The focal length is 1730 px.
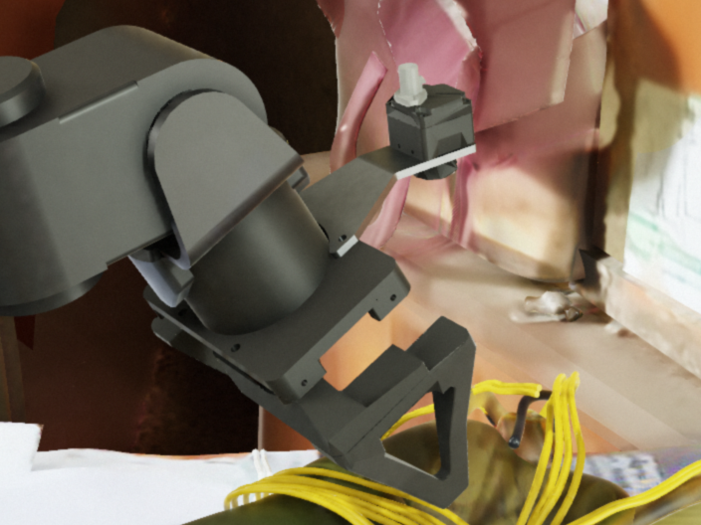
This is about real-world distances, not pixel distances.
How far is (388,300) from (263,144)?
7.7cm

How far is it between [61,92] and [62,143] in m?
0.023

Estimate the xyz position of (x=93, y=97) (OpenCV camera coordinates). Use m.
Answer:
(-0.083, -0.053, 0.559)

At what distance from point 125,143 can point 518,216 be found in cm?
60.4

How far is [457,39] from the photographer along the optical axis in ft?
3.801

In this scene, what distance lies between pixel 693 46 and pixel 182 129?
495 millimetres

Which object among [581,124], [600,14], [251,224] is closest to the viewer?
[251,224]

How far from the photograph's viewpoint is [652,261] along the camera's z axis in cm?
106.4

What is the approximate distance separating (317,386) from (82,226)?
0.356 ft

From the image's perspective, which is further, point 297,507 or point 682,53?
point 682,53

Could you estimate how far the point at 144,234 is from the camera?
582 millimetres

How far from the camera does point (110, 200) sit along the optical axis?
571 millimetres

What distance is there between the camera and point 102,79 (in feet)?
1.875

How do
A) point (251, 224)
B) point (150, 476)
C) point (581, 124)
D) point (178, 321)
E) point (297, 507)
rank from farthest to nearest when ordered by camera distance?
1. point (581, 124)
2. point (150, 476)
3. point (297, 507)
4. point (178, 321)
5. point (251, 224)

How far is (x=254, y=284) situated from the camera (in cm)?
61.7

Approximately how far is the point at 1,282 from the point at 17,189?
35mm

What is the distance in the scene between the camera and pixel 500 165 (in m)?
1.128

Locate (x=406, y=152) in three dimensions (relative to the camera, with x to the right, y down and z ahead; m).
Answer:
(0.022, -0.043, 0.671)

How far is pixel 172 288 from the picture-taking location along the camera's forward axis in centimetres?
61.4

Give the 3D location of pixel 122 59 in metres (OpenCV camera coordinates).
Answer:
(-0.077, -0.069, 0.583)

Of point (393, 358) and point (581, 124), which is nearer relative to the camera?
point (393, 358)

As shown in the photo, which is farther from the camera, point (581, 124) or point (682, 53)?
point (581, 124)

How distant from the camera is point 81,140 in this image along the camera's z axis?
21.97 inches
